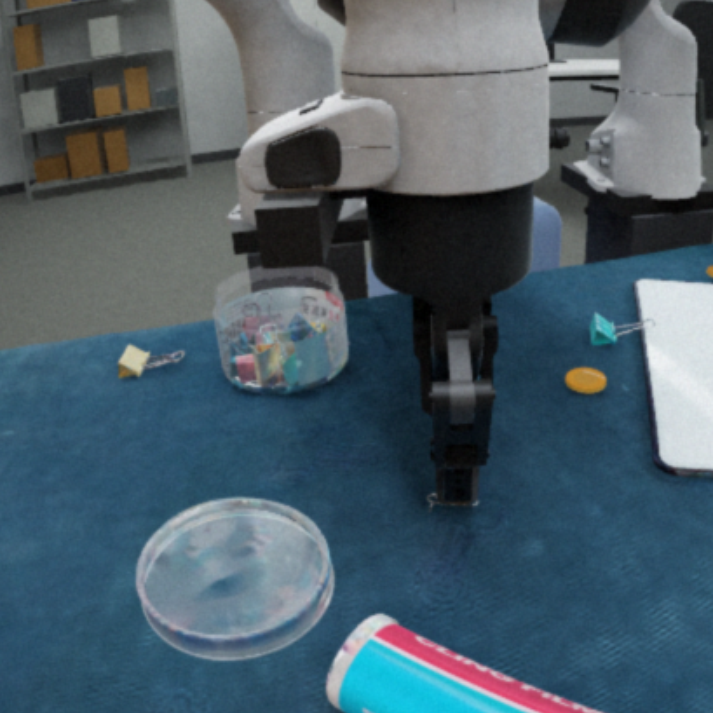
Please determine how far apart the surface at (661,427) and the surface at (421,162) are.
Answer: ~27.0 cm
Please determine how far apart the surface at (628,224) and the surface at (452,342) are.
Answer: ~64.8 cm
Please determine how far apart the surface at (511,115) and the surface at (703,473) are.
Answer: ~25.7 cm
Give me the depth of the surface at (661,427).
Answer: ~39.9 cm
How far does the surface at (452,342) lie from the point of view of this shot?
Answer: ~27.7 cm
